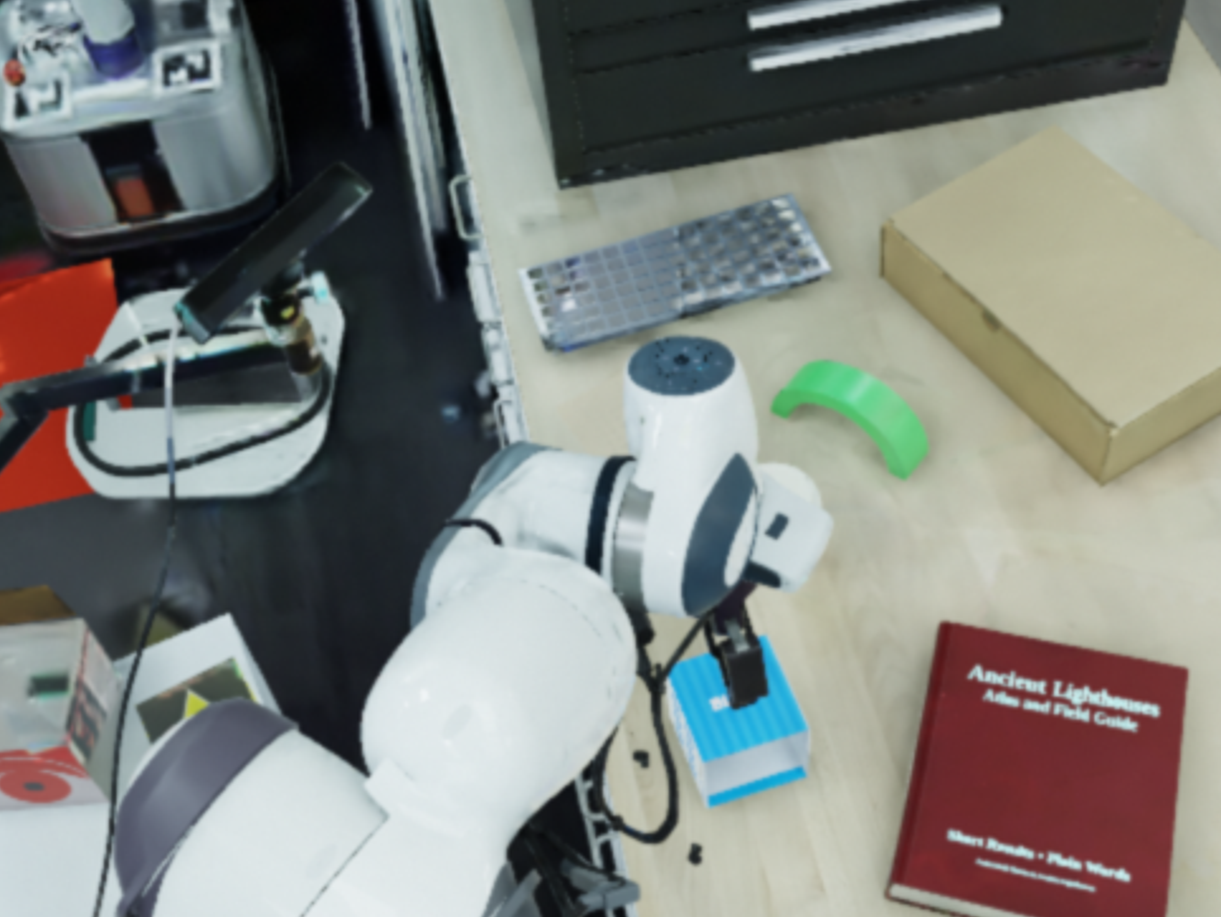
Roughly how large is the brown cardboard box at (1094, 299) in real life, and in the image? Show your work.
Actual size ≈ 33.2 cm
Edges: (964, 175), (1218, 416)
Apparent size = sqrt((1218 - 964)^2 + (416 - 175)^2) = 350 px
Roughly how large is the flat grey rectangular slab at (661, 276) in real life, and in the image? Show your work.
Actual size ≈ 30.0 cm
Edges: (532, 314), (812, 234)
Apparent size = sqrt((812 - 532)^2 + (314 - 234)^2) = 291 px
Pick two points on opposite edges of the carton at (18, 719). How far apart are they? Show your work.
Actual size ≈ 23.9 cm
Edges: (7, 590), (27, 810)
Apparent size = sqrt((27 - 7)^2 + (810 - 590)^2) = 221 px
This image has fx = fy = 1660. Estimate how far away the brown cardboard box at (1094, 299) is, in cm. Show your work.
Depth = focal length * actual size / apparent size = 1660 * 33.2 / 350 = 157.5 cm
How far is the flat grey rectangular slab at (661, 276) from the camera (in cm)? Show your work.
Depth = focal length * actual size / apparent size = 1660 * 30.0 / 291 = 171.1 cm
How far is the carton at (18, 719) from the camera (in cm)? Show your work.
Depth = focal length * actual size / apparent size = 1660 * 23.9 / 221 = 179.5 cm
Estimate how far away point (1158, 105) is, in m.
1.766
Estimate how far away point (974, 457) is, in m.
1.553
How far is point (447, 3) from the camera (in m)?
2.068
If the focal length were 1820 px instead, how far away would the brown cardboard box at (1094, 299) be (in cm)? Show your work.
Depth = focal length * actual size / apparent size = 1820 * 33.2 / 350 = 172.6 cm
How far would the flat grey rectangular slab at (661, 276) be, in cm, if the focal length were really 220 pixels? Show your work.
Depth = focal length * actual size / apparent size = 220 * 30.0 / 291 = 22.7 cm
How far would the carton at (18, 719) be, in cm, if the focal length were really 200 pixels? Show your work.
Depth = focal length * actual size / apparent size = 200 * 23.9 / 221 = 21.6 cm
